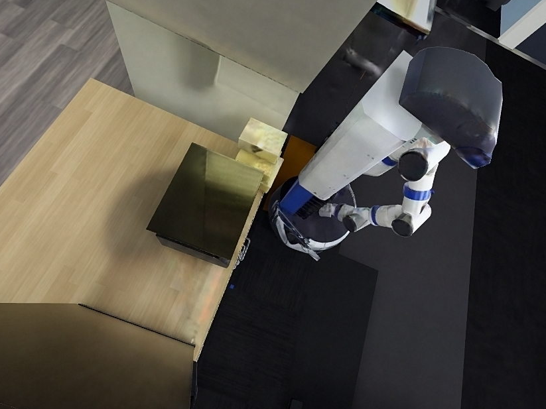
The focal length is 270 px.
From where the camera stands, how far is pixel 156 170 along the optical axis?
105.4 centimetres

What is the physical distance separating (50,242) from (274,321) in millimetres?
1356

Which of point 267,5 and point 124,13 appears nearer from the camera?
point 267,5

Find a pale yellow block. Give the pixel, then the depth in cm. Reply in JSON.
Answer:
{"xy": [257, 132], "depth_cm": 103.7}

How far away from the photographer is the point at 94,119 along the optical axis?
106.1 centimetres

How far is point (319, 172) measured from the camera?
111.2cm

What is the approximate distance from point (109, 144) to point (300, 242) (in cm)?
112.8

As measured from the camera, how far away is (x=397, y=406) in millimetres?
1804

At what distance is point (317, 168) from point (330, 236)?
0.685 metres

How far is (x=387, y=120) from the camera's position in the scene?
0.800 m

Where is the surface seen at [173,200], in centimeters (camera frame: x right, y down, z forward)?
(-31.6, -1.1, 84.5)

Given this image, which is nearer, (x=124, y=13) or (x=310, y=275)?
(x=124, y=13)

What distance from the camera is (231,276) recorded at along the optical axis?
1814mm

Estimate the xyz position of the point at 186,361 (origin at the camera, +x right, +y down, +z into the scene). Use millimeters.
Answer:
(-197, 358, 594)

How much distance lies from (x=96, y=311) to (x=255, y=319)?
1.133 metres

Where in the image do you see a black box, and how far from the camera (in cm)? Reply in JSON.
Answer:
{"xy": [205, 203], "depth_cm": 86.7}

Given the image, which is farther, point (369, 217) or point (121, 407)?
point (369, 217)

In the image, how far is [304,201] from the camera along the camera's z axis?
143.6 cm

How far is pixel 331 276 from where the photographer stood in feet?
6.555
